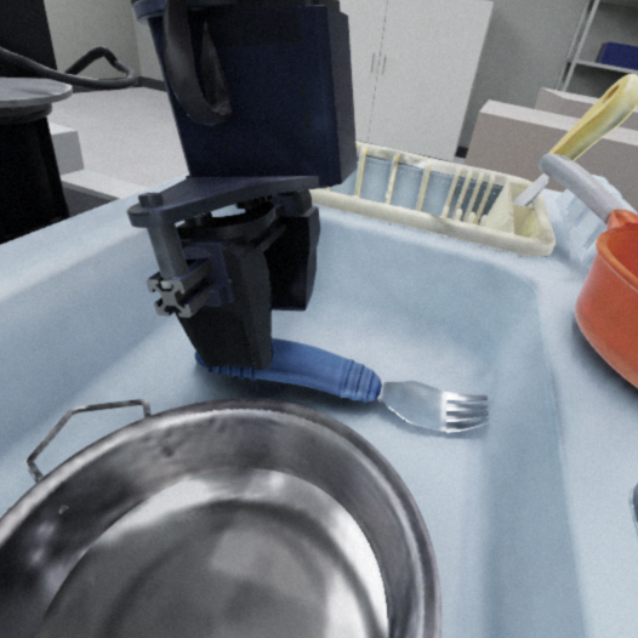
From the camera's point of view, which is nearer: the knife at (594,123) or the yellow dish rack at (529,224)?
(A) the yellow dish rack (B) the knife
B
Is the blue handled fork at (421,403) in excess of 3 inches from the lens?
(A) No (B) Yes
B
Where along the depth axis is pixel (330,135), counting from the camera?
(A) 4.5 inches (B) 7.2 inches
A
At what distance from the camera does pixel (184,409) appear?
(A) 24.7 inches (B) 8.5 inches (C) 14.5 inches (D) 5.0 inches
D
What's the z-distance of pixel (180,400) from the camera?
(A) 7.1 inches (B) 51.1 inches (C) 13.6 inches (D) 26.4 inches
A
